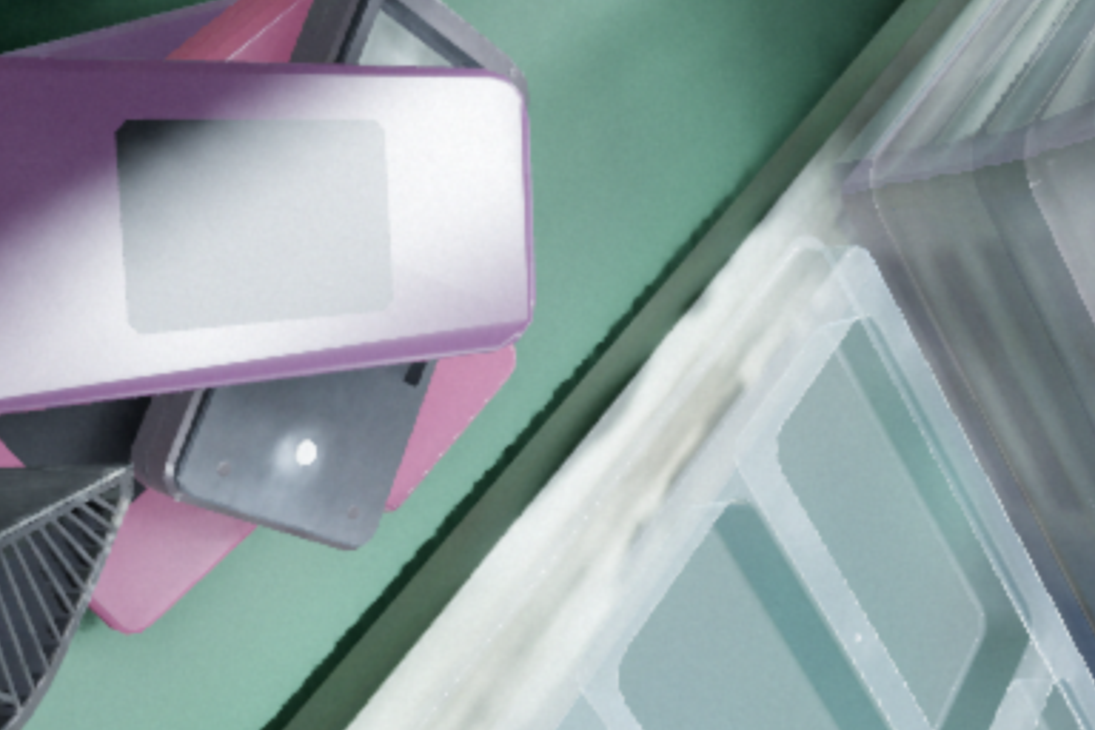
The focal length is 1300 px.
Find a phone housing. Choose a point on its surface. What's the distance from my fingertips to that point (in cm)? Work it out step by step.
Where the fingertips would meet: at (67, 208), depth ≈ 19.4 cm
Phone housing: at (52, 266), depth ≈ 19.8 cm
Forward = object depth − fingertip depth = 19.8 − 19.4 = 0.4 cm
Right of the fingertips ≈ -0.3 cm
Down from the fingertips ≈ 0.9 cm
Total distance = √(forward² + right² + down²) = √(0.4² + (-0.3)² + 0.9²) = 1.0 cm
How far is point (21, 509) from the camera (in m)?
0.16
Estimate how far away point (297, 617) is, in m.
0.30
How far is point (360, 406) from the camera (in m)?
0.26
